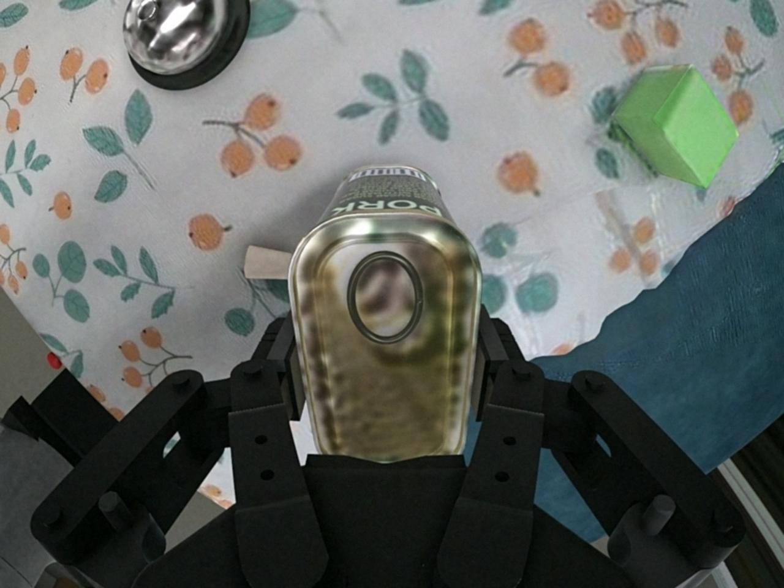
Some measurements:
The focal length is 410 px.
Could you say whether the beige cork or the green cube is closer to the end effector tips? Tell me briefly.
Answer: Looks like the beige cork.
